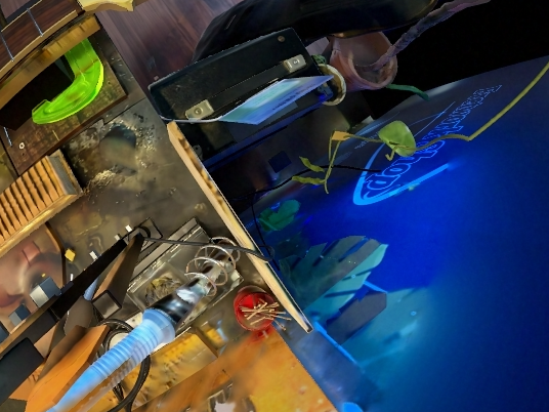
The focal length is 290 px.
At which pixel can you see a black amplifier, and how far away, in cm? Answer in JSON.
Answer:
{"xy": [206, 88], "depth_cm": 47.7}

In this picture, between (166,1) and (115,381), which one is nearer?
(115,381)

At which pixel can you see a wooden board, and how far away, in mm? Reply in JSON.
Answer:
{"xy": [242, 233], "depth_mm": 266}

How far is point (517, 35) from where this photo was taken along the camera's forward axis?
0.755 metres

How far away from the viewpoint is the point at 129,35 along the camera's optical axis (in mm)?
1040

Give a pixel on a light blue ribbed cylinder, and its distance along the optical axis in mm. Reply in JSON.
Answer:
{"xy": [151, 333], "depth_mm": 183}

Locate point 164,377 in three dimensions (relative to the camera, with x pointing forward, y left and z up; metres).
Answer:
(0.307, 0.140, -0.222)

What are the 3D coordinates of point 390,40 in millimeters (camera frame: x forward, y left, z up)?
(1384, -677, 952)

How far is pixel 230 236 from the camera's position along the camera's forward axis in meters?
0.348

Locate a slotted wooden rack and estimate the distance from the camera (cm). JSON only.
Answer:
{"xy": [33, 197], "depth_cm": 22.4}

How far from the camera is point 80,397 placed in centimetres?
11.8

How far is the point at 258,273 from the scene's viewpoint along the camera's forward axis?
0.362m

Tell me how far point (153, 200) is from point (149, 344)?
183mm

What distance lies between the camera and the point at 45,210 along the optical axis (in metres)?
0.231

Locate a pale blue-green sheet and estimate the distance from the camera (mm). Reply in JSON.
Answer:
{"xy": [261, 103], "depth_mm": 434}

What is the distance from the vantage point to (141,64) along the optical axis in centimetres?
107.2

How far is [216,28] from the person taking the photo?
2.890 feet

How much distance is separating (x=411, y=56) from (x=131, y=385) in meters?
1.781

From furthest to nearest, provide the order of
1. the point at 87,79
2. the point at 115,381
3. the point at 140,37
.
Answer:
1. the point at 140,37
2. the point at 87,79
3. the point at 115,381

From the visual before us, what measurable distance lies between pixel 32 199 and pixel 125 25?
1.236 m

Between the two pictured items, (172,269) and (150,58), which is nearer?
(172,269)

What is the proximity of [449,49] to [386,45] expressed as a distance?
695mm
